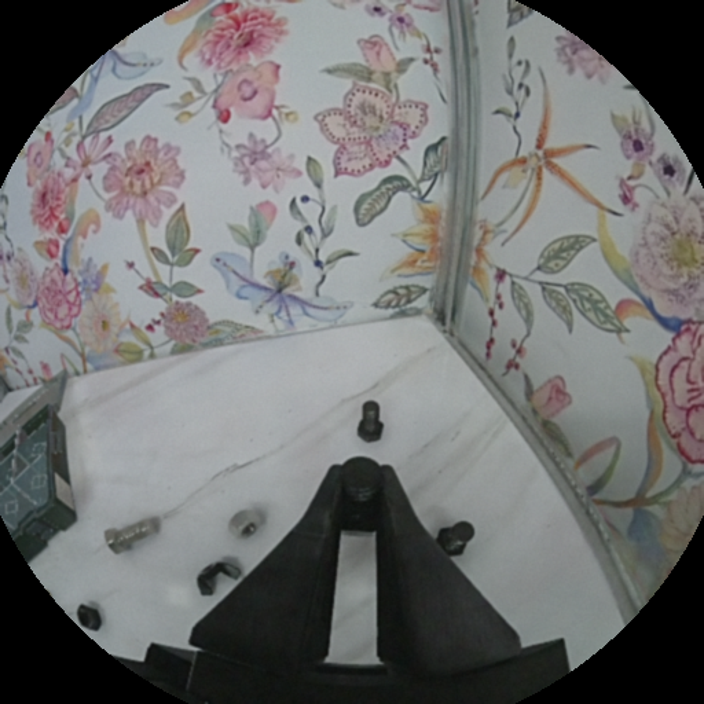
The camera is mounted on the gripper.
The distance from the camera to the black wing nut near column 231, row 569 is 14 centimeters.
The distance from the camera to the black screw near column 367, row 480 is 8 centimeters.
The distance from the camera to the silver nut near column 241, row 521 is 16 centimeters.
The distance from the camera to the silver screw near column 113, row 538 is 12 centimeters.
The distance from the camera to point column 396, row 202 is 36 centimeters.
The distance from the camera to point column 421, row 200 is 36 centimeters.
